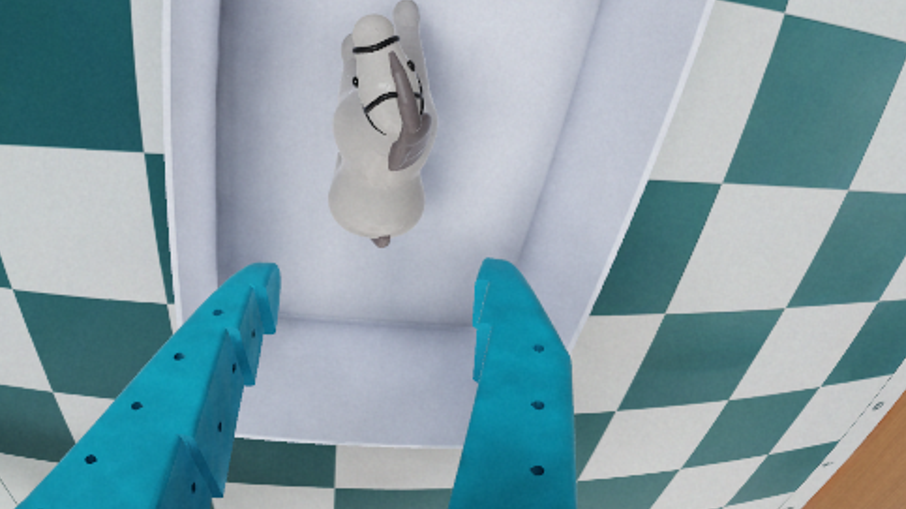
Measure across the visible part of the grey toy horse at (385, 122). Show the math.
True span: about 2.1 cm
Endpoints: (332, 119), (438, 125)
Apparent span = sqrt((438 - 332)^2 + (125 - 119)^2) = 106 px
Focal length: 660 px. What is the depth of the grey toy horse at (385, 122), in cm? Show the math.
Distance from the camera = focal length * true span / apparent span = 660 * 2.1 / 106 = 13.1 cm
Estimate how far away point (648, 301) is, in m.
0.220
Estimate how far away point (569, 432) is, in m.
0.076
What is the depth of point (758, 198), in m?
0.199
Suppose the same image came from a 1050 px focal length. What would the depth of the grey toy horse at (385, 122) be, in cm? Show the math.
Distance from the camera = focal length * true span / apparent span = 1050 * 2.1 / 106 = 20.8 cm
